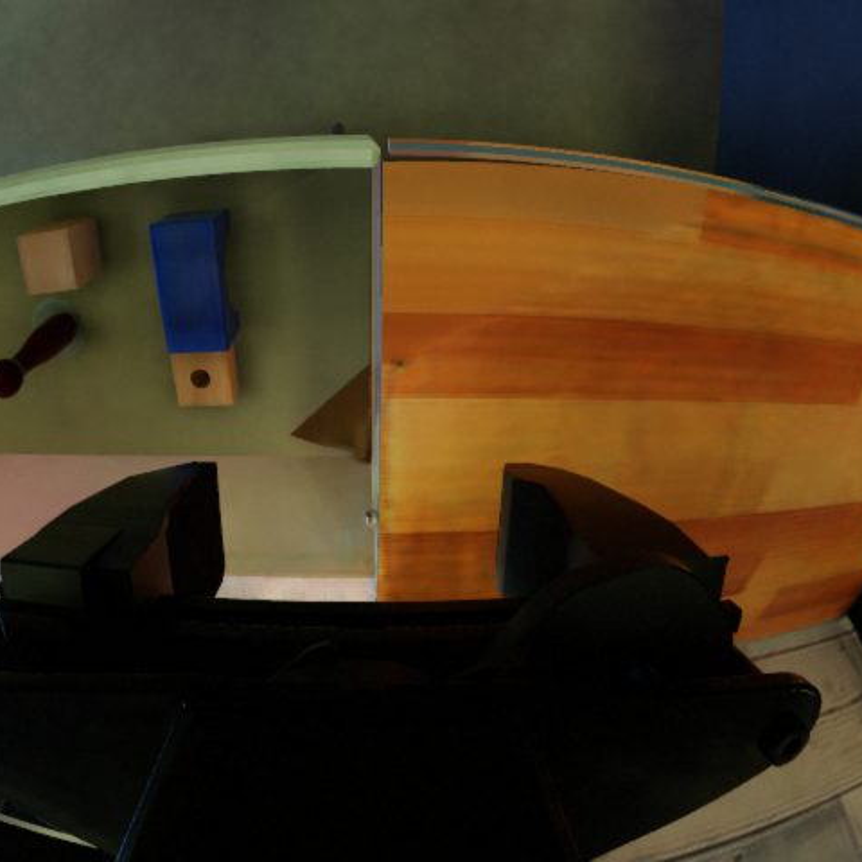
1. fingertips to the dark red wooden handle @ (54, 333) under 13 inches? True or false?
true
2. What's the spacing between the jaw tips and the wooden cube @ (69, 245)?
about 7.7 inches
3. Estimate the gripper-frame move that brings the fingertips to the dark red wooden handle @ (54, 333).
left by 5.9 inches / up by 1.5 inches / forward by 5.8 inches
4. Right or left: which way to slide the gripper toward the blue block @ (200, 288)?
left
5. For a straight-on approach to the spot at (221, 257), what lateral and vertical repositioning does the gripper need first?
left by 2.4 inches / up by 2.6 inches
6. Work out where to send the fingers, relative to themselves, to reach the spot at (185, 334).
left by 3.1 inches / up by 1.3 inches / forward by 5.6 inches
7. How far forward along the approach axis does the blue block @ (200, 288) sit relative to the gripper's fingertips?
about 5.3 inches
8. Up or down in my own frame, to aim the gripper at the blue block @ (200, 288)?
up
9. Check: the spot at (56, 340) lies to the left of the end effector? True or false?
true
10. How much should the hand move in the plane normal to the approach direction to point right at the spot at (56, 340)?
left by 5.9 inches / up by 1.3 inches
